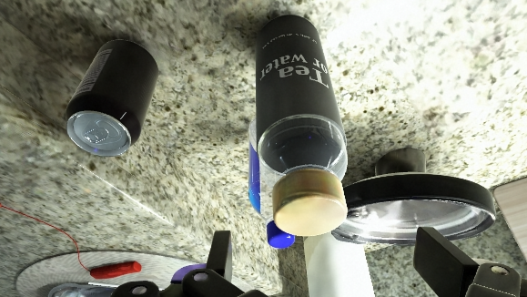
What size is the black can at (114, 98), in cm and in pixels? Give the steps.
Actual span ≈ 12.5 cm
Edge pixels: (88, 152), (141, 46)
Apparent span = √((141 − 88)² + (152 − 46)²) = 119 px
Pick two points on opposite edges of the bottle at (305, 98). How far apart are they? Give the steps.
Actual span ≈ 6.6 cm
Edge pixels: (255, 104), (334, 95)
Apparent span = √((334 − 255)² + (104 − 95)²) = 80 px
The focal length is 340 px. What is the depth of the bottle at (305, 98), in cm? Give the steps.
Distance = focal length × actual span ÷ apparent span = 340 × 6.6 ÷ 80 = 28.1 cm
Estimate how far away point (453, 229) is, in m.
0.519
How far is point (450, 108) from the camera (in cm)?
44.7
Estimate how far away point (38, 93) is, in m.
0.345
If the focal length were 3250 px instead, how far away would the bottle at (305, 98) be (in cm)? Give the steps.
Distance = focal length × actual span ÷ apparent span = 3250 × 6.6 ÷ 80 = 268.1 cm
